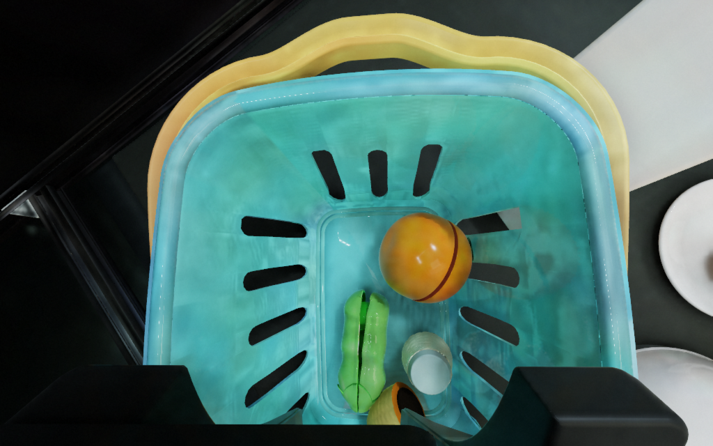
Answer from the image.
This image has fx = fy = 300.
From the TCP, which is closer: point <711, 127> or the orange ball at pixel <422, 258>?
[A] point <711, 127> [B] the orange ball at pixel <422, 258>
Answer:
B
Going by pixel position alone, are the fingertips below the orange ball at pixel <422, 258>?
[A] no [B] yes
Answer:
B
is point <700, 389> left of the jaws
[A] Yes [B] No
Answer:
B
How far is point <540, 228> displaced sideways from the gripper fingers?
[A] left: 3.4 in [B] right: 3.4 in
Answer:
B
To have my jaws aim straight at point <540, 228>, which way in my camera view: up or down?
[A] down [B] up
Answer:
B
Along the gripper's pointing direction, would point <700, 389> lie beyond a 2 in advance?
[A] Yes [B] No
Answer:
B
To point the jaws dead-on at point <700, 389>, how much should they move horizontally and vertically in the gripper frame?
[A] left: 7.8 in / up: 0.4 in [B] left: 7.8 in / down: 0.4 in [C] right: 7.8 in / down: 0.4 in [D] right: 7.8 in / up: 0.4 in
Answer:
C
